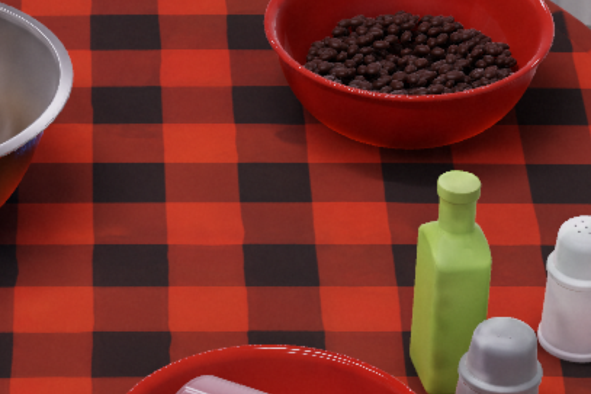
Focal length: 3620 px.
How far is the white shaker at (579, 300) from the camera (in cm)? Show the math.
True span ≈ 7.7 cm
Edges: (577, 361), (583, 216)
Span in pixels = √((583 − 577)² + (361 − 216)²) = 145 px
Distance from the camera = focal length × true span / span in pixels = 3620 × 7.7 / 145 = 192.2 cm
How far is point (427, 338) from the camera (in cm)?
182.5
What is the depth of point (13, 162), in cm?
190.5
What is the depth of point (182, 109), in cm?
205.6
